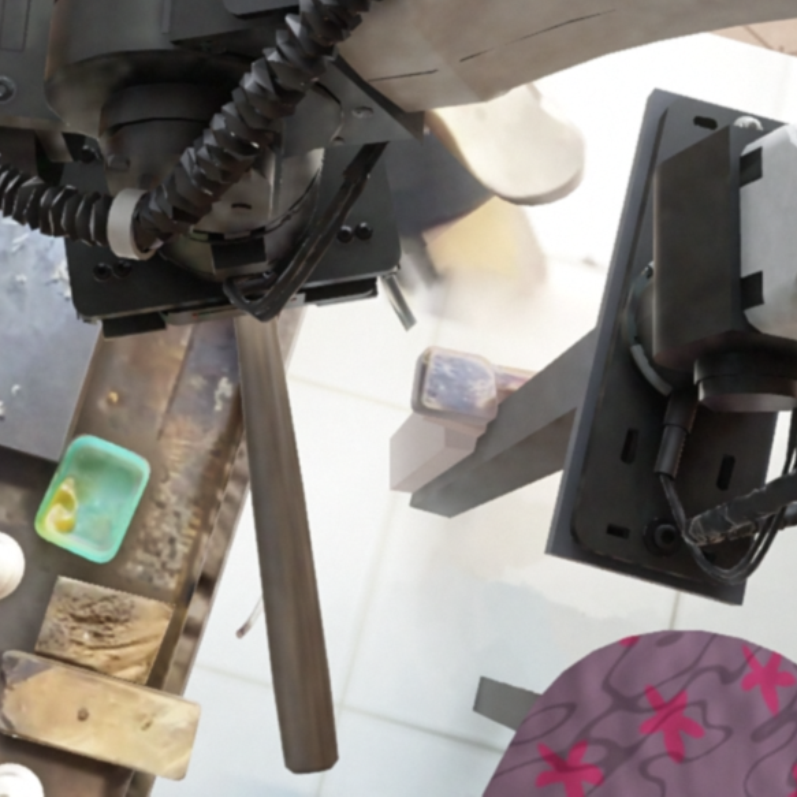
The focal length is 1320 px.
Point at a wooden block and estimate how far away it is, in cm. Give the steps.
Position in the image: (77, 699)
Opposite edges: (84, 755), (125, 592)
Size in pixels = √((125 - 84)² + (755 - 592)²) = 168 px
True size ≈ 6.4 cm
Distance = focal length × true size / size in pixels = 1320 × 6.4 / 168 = 50.3 cm
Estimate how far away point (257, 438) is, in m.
0.542
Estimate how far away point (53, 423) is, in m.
0.537
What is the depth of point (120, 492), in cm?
54.7
